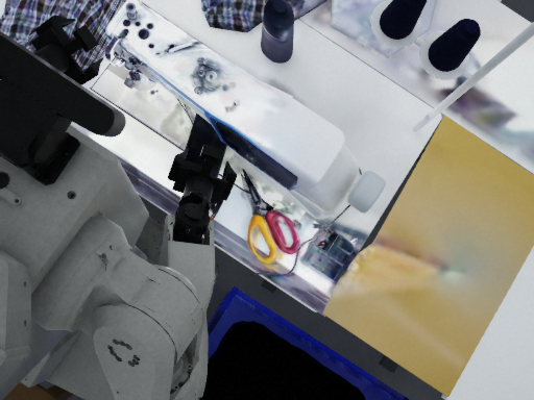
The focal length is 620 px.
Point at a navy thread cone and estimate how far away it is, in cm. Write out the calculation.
Pixel: (457, 50)
Edge pixels: (444, 33), (467, 56)
Apparent span = √((467 - 444)² + (56 - 33)²) = 33 px
Actual span ≈ 5.6 cm
Distance from the camera = focal length · actual span / apparent span = 620 · 5.6 / 33 = 105.2 cm
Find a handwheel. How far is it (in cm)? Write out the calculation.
Pixel: (369, 186)
Edge pixels: (355, 208), (377, 174)
Apparent span = √((377 - 355)² + (208 - 174)²) = 40 px
Actual span ≈ 7.8 cm
Distance from the camera = focal length · actual span / apparent span = 620 · 7.8 / 40 = 120.9 cm
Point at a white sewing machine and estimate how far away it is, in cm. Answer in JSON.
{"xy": [272, 157], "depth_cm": 116.3}
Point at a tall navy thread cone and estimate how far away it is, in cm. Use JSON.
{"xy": [278, 26], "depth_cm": 124.5}
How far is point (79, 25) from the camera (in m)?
1.40
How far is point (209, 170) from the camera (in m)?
1.24
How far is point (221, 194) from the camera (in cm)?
130.0
